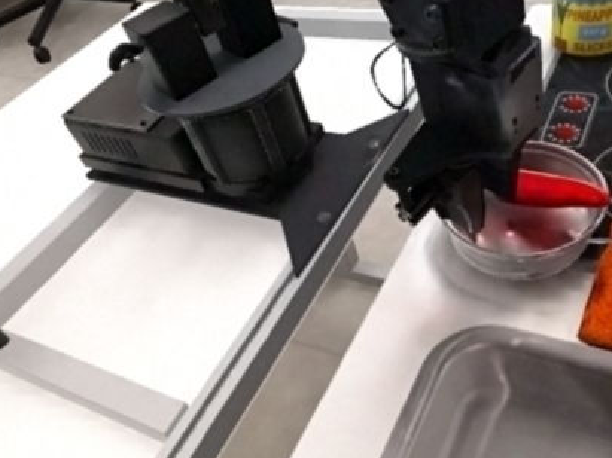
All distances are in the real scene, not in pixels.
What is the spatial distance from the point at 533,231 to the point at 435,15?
0.20 meters

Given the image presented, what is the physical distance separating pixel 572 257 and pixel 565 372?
6.4 cm

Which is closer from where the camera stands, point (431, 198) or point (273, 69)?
point (431, 198)

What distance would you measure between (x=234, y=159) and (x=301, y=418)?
22.91 inches

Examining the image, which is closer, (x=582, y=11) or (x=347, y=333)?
(x=582, y=11)

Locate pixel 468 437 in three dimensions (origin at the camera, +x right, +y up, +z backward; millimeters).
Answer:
(91, -118, -314)

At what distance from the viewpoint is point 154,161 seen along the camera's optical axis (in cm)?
45.6

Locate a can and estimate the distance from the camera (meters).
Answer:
(578, 24), 0.437 meters

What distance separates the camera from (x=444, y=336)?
0.31 meters

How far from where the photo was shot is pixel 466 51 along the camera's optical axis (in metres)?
0.19

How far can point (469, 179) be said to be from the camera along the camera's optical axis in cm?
25.4

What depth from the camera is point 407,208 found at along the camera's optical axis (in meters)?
0.25

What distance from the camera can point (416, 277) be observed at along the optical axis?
0.35 meters

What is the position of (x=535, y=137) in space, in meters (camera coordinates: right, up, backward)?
(0.166, 0.066, -0.399)

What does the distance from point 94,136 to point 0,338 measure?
0.17 m

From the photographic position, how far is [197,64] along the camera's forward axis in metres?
0.38

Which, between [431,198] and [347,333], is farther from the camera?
[347,333]

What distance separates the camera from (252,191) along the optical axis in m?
0.42

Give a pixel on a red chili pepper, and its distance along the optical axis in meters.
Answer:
[579,194], 0.305 meters
